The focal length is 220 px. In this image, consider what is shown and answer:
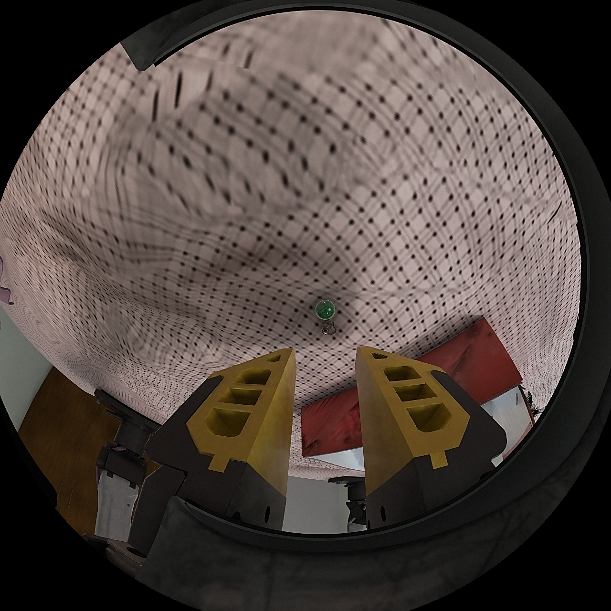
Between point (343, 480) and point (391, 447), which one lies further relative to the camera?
point (343, 480)

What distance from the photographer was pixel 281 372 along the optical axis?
2.82 inches

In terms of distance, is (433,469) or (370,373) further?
(370,373)

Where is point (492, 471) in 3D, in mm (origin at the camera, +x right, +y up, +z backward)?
(12, -11, -8)

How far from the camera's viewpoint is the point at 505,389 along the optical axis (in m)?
0.078

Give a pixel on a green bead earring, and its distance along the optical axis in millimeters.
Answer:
(327, 308), 107 millimeters

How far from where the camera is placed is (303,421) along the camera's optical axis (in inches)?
6.85

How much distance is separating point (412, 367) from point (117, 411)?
48.2 centimetres

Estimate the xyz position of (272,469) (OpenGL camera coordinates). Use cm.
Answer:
(-1.0, -4.8, -5.2)

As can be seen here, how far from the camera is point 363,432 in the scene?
7.9 centimetres

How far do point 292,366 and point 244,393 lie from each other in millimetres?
31

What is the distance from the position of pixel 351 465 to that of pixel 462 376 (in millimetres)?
161

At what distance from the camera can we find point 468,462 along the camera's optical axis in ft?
0.092

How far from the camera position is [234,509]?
25 millimetres

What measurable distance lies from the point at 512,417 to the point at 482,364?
0.294 ft

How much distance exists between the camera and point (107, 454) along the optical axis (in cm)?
19.6

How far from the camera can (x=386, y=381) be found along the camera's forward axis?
2.44 inches

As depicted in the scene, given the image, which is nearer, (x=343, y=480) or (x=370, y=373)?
(x=370, y=373)
